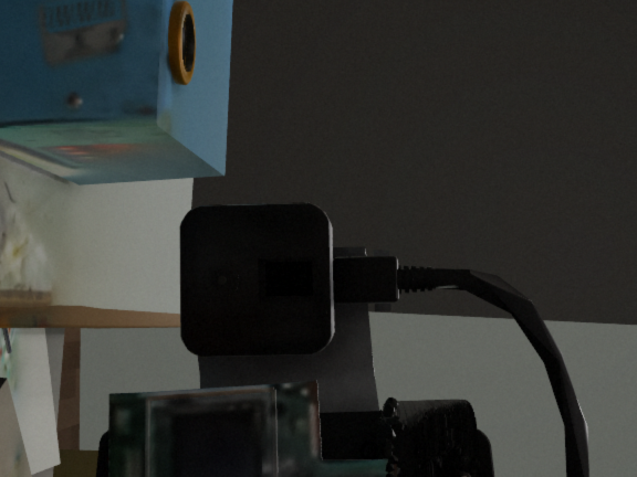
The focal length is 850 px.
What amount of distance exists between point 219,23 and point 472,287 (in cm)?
26.2

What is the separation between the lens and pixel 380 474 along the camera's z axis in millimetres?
134

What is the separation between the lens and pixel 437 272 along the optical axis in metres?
0.242

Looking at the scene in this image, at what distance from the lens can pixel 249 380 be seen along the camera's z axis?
254 millimetres

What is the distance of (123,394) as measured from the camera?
0.139 meters

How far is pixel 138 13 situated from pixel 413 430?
9.30 inches

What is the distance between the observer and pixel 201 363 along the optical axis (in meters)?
0.256

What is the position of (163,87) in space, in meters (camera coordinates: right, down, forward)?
(-0.061, -0.059, 0.336)

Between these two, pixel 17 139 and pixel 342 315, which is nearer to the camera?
pixel 342 315

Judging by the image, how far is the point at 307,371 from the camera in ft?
0.834

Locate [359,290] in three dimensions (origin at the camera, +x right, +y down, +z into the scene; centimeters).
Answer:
(1.2, 1.5, 24.0)

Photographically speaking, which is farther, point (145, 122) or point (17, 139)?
point (17, 139)

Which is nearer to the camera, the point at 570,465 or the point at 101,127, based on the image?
the point at 570,465

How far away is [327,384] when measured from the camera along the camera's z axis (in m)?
0.252

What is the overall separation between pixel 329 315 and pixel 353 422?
30mm

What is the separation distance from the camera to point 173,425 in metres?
0.137

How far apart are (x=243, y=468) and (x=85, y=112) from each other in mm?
224
